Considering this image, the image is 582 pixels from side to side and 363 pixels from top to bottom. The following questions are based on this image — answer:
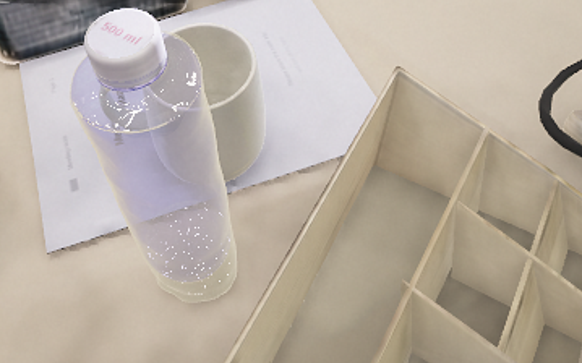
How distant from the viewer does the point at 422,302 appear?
30.8 cm

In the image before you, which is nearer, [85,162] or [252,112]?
[252,112]

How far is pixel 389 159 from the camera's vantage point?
0.434 meters

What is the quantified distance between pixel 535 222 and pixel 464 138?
0.284 feet

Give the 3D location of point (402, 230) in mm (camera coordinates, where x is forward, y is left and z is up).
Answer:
(423, -77, -32)

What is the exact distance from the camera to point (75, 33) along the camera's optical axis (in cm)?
51.2

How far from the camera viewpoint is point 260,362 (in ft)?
1.084

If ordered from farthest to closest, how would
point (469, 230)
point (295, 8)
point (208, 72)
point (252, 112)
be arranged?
point (295, 8)
point (208, 72)
point (252, 112)
point (469, 230)

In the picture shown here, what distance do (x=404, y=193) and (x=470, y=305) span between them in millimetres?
87

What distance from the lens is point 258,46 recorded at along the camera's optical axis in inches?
20.22

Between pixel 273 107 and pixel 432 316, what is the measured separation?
226mm

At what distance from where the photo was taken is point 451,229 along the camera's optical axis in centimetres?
35.3

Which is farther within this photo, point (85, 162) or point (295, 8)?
point (295, 8)

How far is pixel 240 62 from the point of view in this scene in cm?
41.8

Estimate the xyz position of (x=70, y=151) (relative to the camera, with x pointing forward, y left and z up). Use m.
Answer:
(0.450, 0.187, 0.025)

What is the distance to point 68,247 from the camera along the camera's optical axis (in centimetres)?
40.7

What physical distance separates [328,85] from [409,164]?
0.110 meters

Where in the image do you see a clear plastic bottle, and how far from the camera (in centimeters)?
(148, 162), 22.9 centimeters
